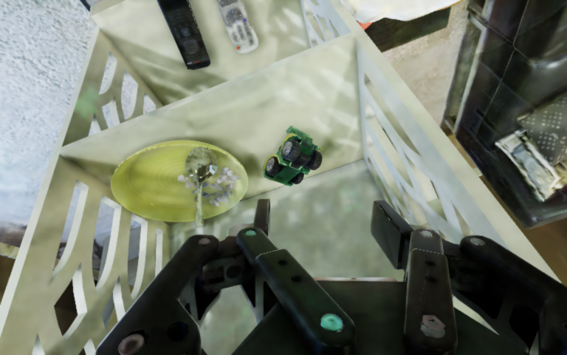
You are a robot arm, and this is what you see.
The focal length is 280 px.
Q: distance between the green toy vehicle located at (x=287, y=163) and the yellow-green plate located at (x=169, y=202) (centimeters)?
Answer: Approx. 21.3cm.
Where along the depth axis is the black remote located at (x=192, y=38), counting from the camera (centimeters)?
Answer: Approx. 54.8cm.
Let me check the distance from the black remote located at (x=192, y=38) to the white remote located at (x=239, y=38). (in centimeters)
Answer: Approx. 9.1cm.
What's the z-distance of the green toy vehicle located at (x=287, y=163) from the camera (centimeters)?
Answer: Approx. 37.8cm.
nearer the camera? the white remote located at (x=239, y=38) or the silver utensil located at (x=200, y=157)
Answer: The silver utensil.
For this image, determine the depth of the spot at (x=86, y=267). (in centimeters)
Answer: Approx. 32.1cm.
Figure out whether the spot at (x=463, y=26) or the yellow-green plate located at (x=169, y=202) is nearer the camera.
Answer: The yellow-green plate located at (x=169, y=202).
So which is further, the spot at (x=15, y=181) or the spot at (x=83, y=311)?
Answer: The spot at (x=15, y=181).
